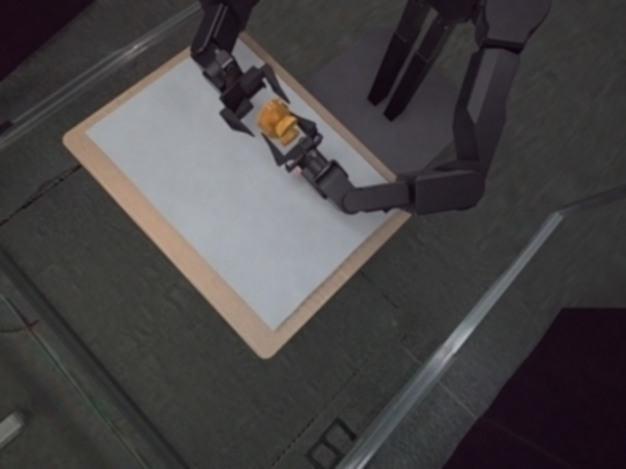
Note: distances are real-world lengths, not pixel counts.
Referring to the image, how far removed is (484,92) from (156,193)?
0.803 m

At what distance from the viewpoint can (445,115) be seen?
140.0 cm

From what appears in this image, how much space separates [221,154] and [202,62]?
0.232 metres

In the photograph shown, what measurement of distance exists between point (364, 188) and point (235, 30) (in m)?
0.504

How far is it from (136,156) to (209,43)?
1.135 feet

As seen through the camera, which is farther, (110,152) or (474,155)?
(110,152)

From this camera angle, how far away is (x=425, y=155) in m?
1.352

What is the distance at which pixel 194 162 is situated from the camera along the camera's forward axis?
0.877 m

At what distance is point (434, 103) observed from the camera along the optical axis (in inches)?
55.37

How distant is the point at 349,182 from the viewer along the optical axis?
2.325 feet

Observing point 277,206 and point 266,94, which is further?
point 266,94

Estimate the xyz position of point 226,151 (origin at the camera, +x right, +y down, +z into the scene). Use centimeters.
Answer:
(-23.4, -22.5, 89.2)

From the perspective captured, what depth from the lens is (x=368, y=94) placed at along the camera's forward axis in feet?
4.439

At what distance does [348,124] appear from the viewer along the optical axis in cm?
135.0

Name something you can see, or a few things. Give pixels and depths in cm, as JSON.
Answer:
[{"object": "yellow soap dish", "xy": [269, 121], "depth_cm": 65.4}]

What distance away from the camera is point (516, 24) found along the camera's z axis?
65.4cm

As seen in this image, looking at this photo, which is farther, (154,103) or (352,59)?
(352,59)

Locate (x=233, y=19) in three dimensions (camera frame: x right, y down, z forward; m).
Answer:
(-0.191, -0.515, 0.794)
